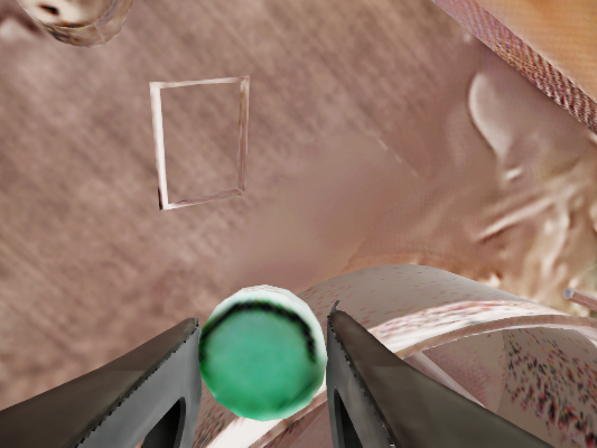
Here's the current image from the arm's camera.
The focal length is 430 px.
how far away is the green bottle cap seen at column 277, row 364 from the camera in this shot
A. 29 millimetres
B. 94 millimetres
C. 16 millimetres
D. 53 millimetres
B
Which has the larger distance to the camera, pixel column 259, row 338 or pixel column 474, row 345?
A. pixel column 474, row 345
B. pixel column 259, row 338
A
depth from camera for pixel column 232, row 188
A. 170 millimetres
B. 108 millimetres
A
Depth of pixel column 584, row 428 from the viewer?
A. 457 millimetres
B. 750 millimetres
C. 170 millimetres
D. 279 millimetres
C
Give the depth of pixel column 139, row 355 relative to the camera.
A. 72 millimetres
B. 307 millimetres
C. 117 millimetres
D. 189 millimetres
A
